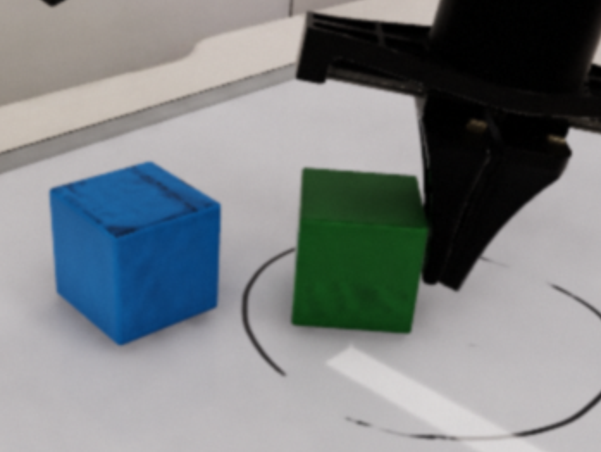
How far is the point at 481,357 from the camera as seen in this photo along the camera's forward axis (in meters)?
0.366

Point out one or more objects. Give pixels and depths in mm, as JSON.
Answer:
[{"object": "green cube", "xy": [352, 282], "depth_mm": 362}, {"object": "blue cube", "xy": [102, 233], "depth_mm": 335}]

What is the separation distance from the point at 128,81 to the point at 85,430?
37.8 centimetres

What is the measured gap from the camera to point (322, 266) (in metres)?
0.359

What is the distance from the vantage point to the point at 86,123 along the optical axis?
0.578 meters

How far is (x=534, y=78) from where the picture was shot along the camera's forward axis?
0.316 m

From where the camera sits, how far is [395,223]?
0.353 m

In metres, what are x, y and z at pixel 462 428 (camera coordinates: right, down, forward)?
(0.057, 0.071, 0.327)

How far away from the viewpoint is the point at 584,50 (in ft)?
1.044

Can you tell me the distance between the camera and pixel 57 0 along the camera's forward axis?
8.45 inches

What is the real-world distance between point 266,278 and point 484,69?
0.138m

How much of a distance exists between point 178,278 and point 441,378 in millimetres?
107

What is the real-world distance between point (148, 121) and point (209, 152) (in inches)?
2.03

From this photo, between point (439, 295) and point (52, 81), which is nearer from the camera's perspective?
point (439, 295)

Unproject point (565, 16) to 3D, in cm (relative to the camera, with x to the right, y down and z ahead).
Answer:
(8.4, -6.6, 30.6)

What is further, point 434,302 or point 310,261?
point 434,302

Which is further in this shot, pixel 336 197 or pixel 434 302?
pixel 434 302

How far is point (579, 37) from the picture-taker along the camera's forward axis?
313 millimetres
